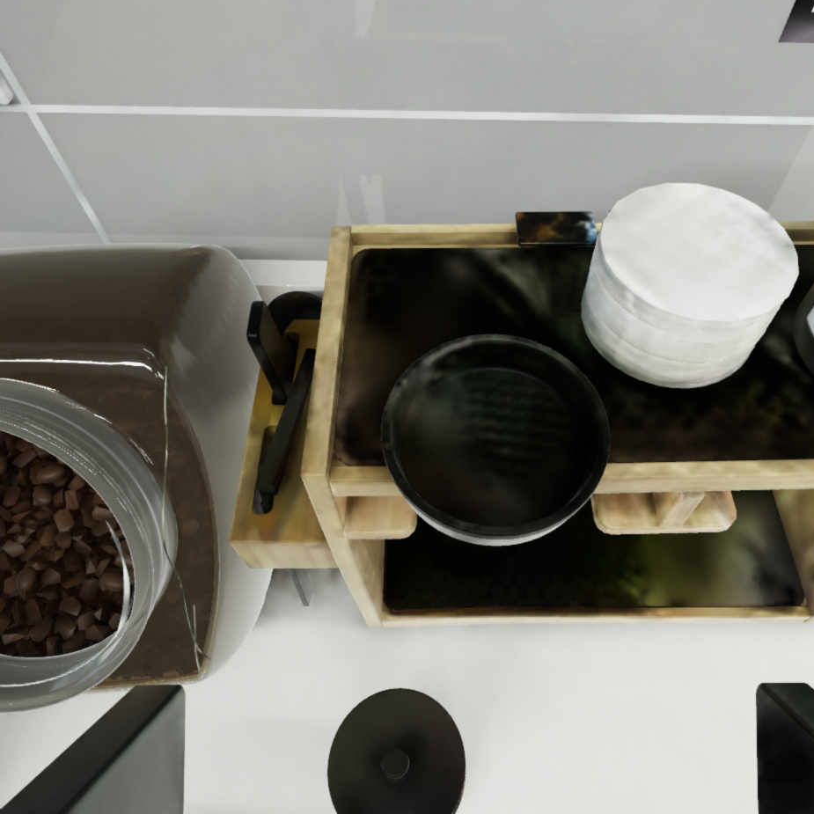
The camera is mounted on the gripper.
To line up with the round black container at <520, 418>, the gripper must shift right.
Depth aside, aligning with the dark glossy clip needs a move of 4.0 centimeters right and 12.0 centimeters up.
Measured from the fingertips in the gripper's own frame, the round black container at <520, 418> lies 2.0 centimeters right, 4.6 centimeters up and 10.4 centimeters forward.
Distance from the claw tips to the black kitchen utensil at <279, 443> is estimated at 17.9 centimeters.
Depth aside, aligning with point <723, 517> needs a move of 9.8 centimeters right and 0.8 centimeters up.
